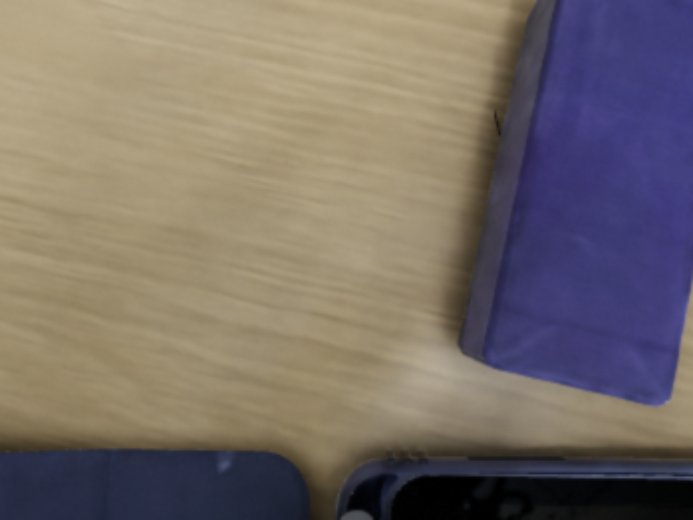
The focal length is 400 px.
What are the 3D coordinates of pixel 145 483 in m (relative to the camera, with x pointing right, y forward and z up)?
(-0.062, 0.123, -0.070)

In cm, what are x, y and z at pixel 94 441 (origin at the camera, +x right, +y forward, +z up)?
(-8.1, 12.9, -5.9)

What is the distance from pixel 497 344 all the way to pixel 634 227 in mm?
48

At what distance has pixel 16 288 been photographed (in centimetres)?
13.6

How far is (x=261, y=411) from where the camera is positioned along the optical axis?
0.419 ft

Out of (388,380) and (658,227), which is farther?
(388,380)

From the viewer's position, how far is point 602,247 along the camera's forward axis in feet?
0.331

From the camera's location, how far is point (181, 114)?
0.468 ft

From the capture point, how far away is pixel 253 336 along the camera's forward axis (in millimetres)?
131

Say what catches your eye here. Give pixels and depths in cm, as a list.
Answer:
- purple box (594, 36): 10.9 cm

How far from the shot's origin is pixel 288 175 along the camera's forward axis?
5.44 inches

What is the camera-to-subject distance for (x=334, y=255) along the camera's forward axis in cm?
13.4

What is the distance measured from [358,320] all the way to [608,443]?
0.089 meters

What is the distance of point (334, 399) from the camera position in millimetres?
127

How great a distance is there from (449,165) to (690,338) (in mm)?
97

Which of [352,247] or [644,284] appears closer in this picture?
[644,284]

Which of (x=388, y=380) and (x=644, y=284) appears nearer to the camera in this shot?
(x=644, y=284)

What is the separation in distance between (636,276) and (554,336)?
2.6 cm
